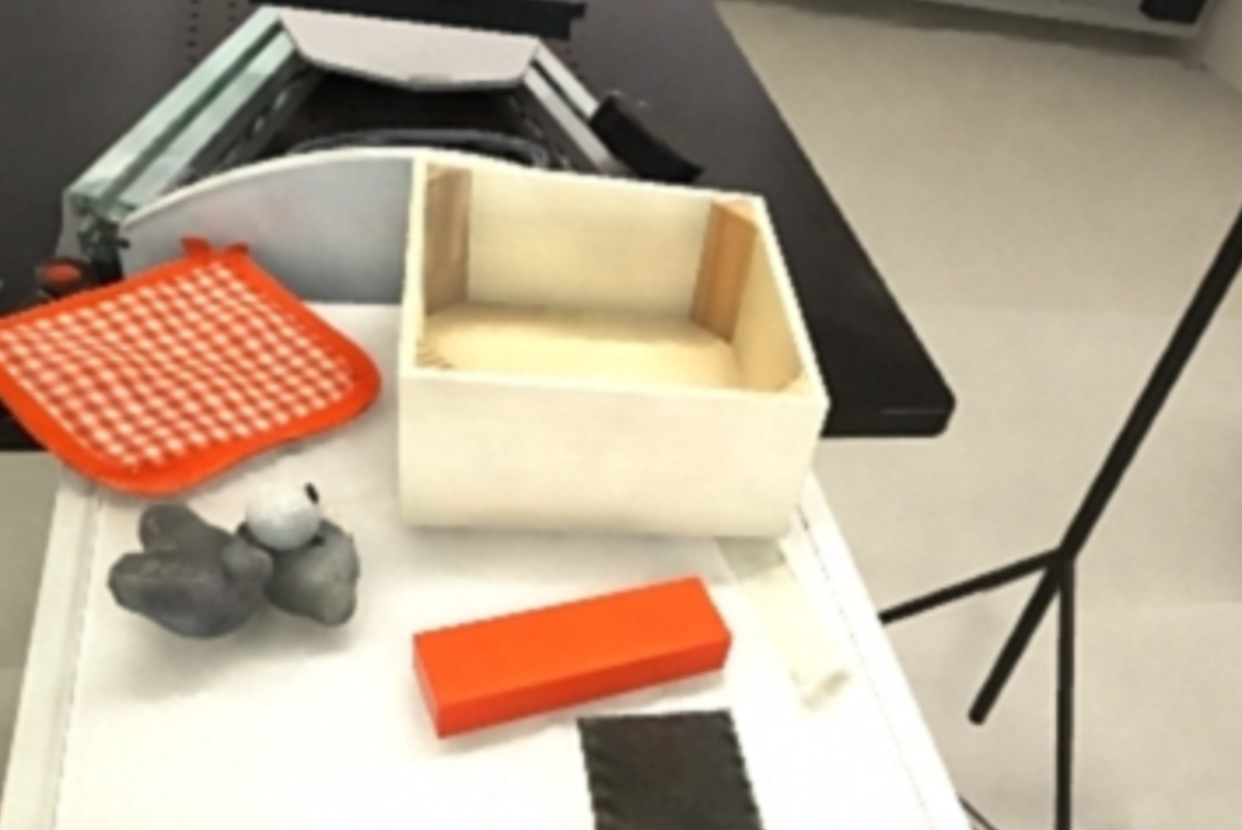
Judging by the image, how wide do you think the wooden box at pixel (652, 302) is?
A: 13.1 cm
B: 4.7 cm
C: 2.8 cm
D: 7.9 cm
A
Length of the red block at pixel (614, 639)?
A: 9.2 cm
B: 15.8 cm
A
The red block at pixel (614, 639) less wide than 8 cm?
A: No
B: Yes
B
